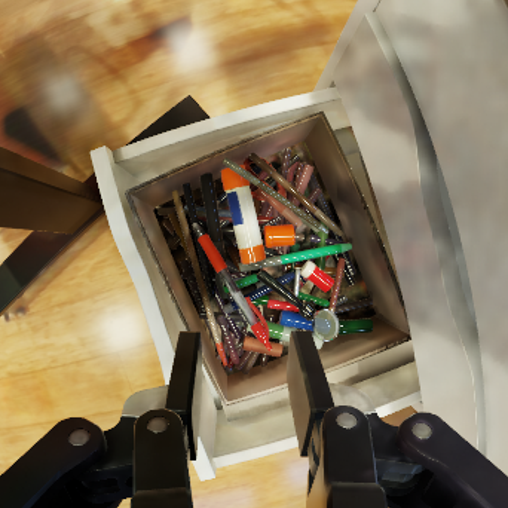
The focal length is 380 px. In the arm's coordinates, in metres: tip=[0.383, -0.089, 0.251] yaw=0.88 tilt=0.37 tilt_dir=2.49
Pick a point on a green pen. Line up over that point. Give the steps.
Green pen: at (284, 260)
Spot straight below the gripper: (237, 282)
Offset right in the image: about 0.047 m
Offset up in the image: about 0.020 m
Image right, in the arm's axes = (cos(yaw), sin(yaw)) = (cos(0.88), sin(0.88)) = (0.637, 0.771)
Image up, in the arm's axes = (-sin(yaw), cos(yaw)) = (-0.771, 0.637)
Move = offset right * image right + offset up * image up = 0.047 * (0.637, 0.771) + 0.020 * (-0.771, 0.637) = (0.015, 0.049) m
Target = tip + move = (0.383, -0.089) + (0.015, 0.049) = (0.398, -0.040) m
Length of the move = sqrt(0.015^2 + 0.049^2) = 0.051 m
Already lined up (within 0.02 m)? 0.051 >= 0.02, so no
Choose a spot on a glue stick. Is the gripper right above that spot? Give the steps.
Glue stick: at (239, 210)
Spot straight below the gripper: (237, 282)
Offset right in the image: about 0.002 m
Offset up in the image: about 0.069 m
Image right, in the arm's axes = (cos(yaw), sin(yaw)) = (cos(0.88), sin(0.88)) = (0.637, 0.771)
Image up, in the arm's axes = (-sin(yaw), cos(yaw)) = (-0.771, 0.637)
Move = offset right * image right + offset up * image up = 0.002 * (0.637, 0.771) + 0.069 * (-0.771, 0.637) = (-0.052, 0.045) m
Target = tip + move = (0.383, -0.089) + (-0.052, 0.045) = (0.331, -0.044) m
Length of the move = sqrt((-0.052)^2 + 0.045^2) = 0.069 m
Lined up (within 0.02 m)? 0.069 >= 0.02, so no
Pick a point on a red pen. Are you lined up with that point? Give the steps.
Red pen: at (202, 236)
Spot straight below the gripper: (237, 282)
Offset right in the image: about -0.034 m
Offset up in the image: about 0.044 m
Image right, in the arm's axes = (cos(yaw), sin(yaw)) = (cos(0.88), sin(0.88)) = (0.637, 0.771)
Image up, in the arm's axes = (-sin(yaw), cos(yaw)) = (-0.771, 0.637)
Move = offset right * image right + offset up * image up = -0.034 * (0.637, 0.771) + 0.044 * (-0.771, 0.637) = (-0.056, 0.002) m
Target = tip + move = (0.383, -0.089) + (-0.056, 0.002) = (0.327, -0.087) m
Length of the move = sqrt((-0.056)^2 + 0.002^2) = 0.056 m
Lined up (within 0.02 m)? 0.056 >= 0.02, so no
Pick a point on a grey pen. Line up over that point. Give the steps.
Grey pen: at (228, 164)
Spot straight below the gripper: (237, 282)
Offset right in the image: about -0.009 m
Offset up in the image: about 0.110 m
Image right, in the arm's axes = (cos(yaw), sin(yaw)) = (cos(0.88), sin(0.88)) = (0.637, 0.771)
Image up, in the arm's axes = (-sin(yaw), cos(yaw)) = (-0.771, 0.637)
Move = offset right * image right + offset up * image up = -0.009 * (0.637, 0.771) + 0.110 * (-0.771, 0.637) = (-0.091, 0.063) m
Target = tip + move = (0.383, -0.089) + (-0.091, 0.063) = (0.292, -0.026) m
Length of the move = sqrt((-0.091)^2 + 0.063^2) = 0.111 m
Already lined up (within 0.02 m)? 0.111 >= 0.02, so no
